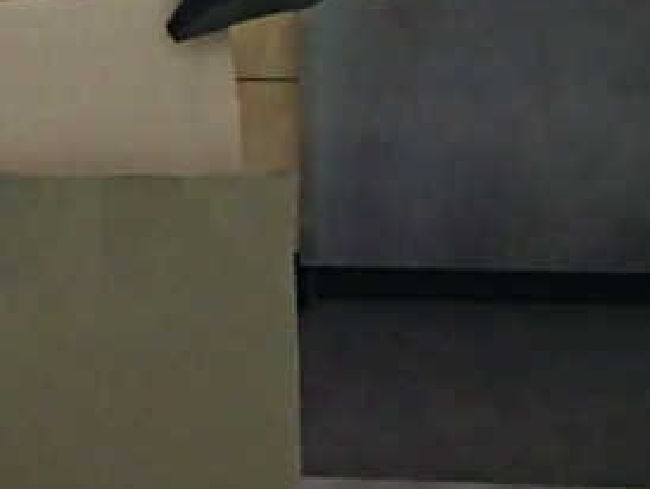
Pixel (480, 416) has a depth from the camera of 255 cm.
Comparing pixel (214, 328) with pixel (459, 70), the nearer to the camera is pixel (214, 328).
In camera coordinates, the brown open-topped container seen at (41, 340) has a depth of 100 cm.
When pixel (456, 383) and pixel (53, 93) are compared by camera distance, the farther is pixel (456, 383).
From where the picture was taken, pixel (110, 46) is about 100 cm away.
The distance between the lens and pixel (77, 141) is 101 cm.
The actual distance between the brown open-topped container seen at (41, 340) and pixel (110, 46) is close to 14 cm.
